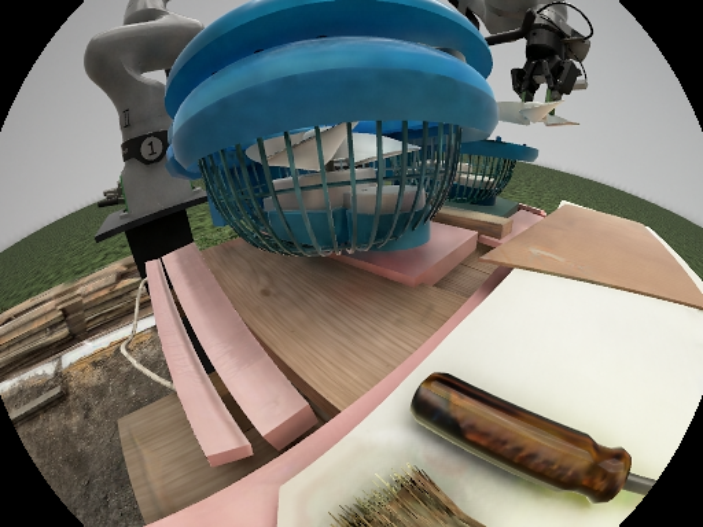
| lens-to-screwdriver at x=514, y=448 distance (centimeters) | 4.5 |
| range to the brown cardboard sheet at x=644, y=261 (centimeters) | 13.0 |
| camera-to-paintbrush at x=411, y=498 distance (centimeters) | 4.6 |
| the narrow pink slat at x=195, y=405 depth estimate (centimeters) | 9.0 |
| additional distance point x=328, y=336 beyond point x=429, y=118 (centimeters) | 5.0 |
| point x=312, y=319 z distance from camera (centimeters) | 16.4 |
